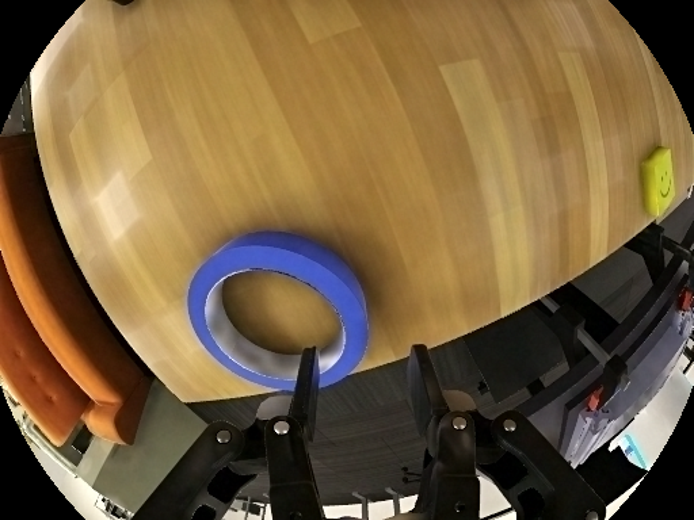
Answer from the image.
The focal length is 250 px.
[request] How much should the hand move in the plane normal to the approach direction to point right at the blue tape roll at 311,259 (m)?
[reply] Slide 0.02 metres to the left and 0.04 metres up.
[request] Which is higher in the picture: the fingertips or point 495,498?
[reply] In the picture, the fingertips appear higher than point 495,498.
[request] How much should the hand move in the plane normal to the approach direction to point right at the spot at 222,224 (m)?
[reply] Slide 0.08 metres to the left and 0.05 metres up.
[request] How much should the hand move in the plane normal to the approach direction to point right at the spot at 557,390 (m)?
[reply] Slide 0.23 metres to the right and 0.13 metres down.
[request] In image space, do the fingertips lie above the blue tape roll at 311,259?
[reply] No.
